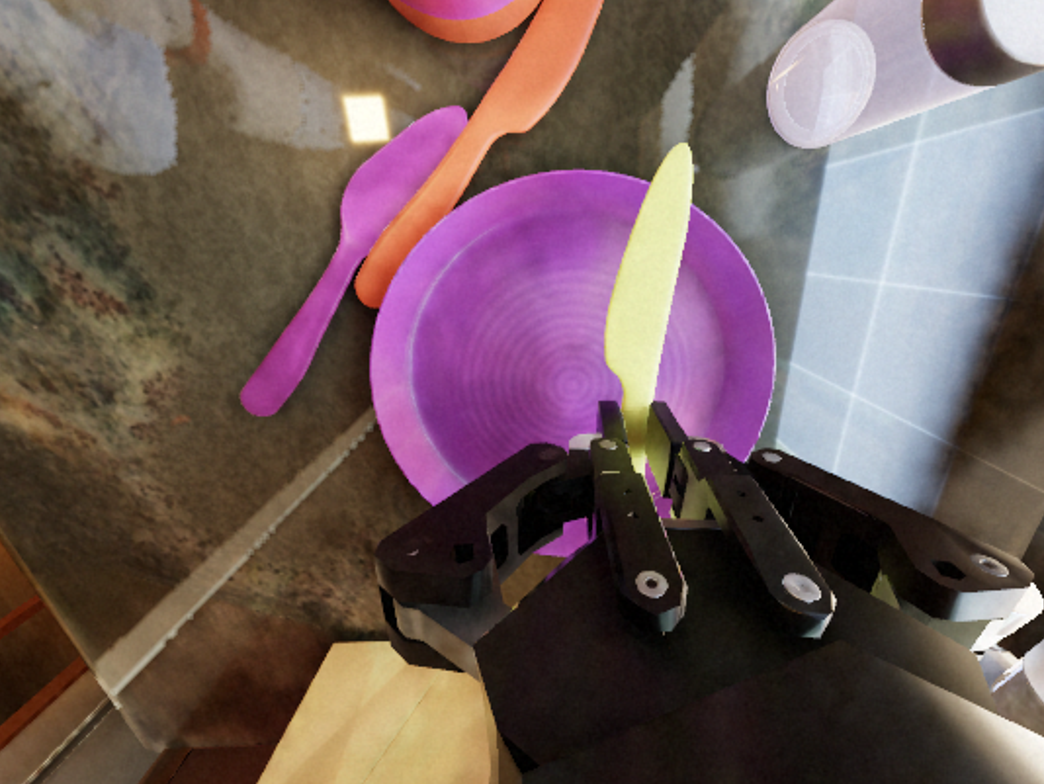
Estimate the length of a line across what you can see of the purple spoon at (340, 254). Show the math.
Real span ≈ 16.5 cm
Opposite edges: (243, 406), (434, 111)
Span in pixels = √((434 - 243)² + (406 - 111)²) = 351 px
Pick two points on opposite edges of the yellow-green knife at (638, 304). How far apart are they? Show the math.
Real span ≈ 2.2 cm
Opposite edges: (610, 300), (670, 310)
Span in pixels = √((670 - 610)² + (310 - 300)²) = 61 px
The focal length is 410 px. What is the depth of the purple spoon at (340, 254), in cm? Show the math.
Depth = focal length × real span / span in pixels = 410 × 16.5 / 351 = 19.3 cm
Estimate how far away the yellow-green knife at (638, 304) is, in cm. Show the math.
Depth = focal length × real span / span in pixels = 410 × 2.2 / 61 = 14.8 cm
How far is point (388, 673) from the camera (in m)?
0.253
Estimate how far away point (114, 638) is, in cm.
27.7
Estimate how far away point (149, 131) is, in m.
0.169
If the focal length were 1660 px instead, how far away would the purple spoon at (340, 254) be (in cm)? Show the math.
Depth = focal length × real span / span in pixels = 1660 × 16.5 / 351 = 78.0 cm
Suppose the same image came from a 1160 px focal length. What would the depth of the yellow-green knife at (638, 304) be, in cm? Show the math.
Depth = focal length × real span / span in pixels = 1160 × 2.2 / 61 = 41.8 cm
